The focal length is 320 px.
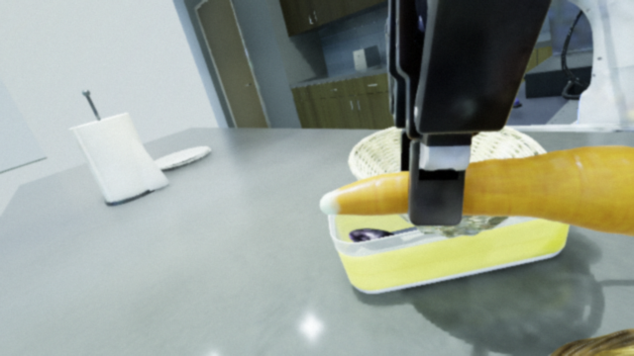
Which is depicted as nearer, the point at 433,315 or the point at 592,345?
the point at 592,345

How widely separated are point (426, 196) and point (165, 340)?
33.5 centimetres

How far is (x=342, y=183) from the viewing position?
0.620 meters

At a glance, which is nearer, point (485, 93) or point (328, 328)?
point (485, 93)

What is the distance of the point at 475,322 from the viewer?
0.270 m

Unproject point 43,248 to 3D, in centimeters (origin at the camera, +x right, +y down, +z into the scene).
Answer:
(-59.4, 15.4, 69.7)

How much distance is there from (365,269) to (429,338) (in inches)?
3.07

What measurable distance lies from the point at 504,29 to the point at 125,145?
0.945 metres

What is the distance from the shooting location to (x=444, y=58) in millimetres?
89

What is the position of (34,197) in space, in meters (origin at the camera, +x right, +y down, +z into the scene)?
(-1.111, 0.076, 1.263)

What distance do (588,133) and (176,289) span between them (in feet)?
2.315

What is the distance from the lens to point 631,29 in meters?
0.585

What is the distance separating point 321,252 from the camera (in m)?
0.422

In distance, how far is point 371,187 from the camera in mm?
151

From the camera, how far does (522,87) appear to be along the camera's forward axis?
130.5 cm

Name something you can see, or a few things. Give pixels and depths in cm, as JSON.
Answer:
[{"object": "white plate", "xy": [173, 156], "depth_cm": 126.8}, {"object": "white paper towel roll", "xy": [125, 177], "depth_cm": 85.5}]

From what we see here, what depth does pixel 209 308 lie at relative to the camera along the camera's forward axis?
14.72 inches

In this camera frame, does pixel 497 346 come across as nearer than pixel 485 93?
No
